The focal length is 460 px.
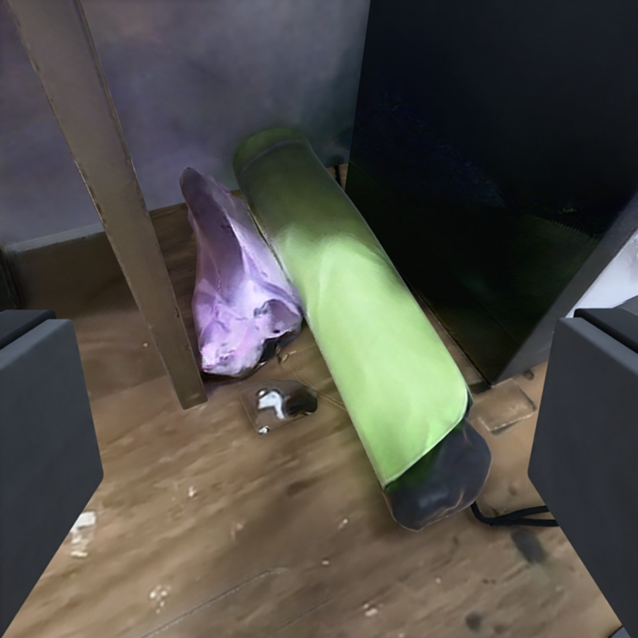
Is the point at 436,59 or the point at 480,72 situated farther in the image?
the point at 436,59

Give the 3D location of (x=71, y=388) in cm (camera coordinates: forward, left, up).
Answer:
(6.3, 3.3, -0.9)

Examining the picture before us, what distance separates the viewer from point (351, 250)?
257 millimetres

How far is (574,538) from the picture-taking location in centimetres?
5.9

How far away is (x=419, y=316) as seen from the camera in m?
0.24

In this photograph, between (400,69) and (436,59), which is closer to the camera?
(436,59)

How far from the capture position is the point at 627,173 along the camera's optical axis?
0.512 feet

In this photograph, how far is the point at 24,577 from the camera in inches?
2.07

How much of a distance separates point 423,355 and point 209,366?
4.26 inches

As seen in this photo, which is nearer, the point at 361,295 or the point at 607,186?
the point at 607,186

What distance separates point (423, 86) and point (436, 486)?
19.0cm

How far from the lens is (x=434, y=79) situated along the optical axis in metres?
0.22

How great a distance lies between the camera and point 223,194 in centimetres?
24.8

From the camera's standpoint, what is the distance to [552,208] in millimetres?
188

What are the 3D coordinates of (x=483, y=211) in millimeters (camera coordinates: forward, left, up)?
(224, -79, 52)

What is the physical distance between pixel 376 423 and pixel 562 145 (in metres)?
0.14
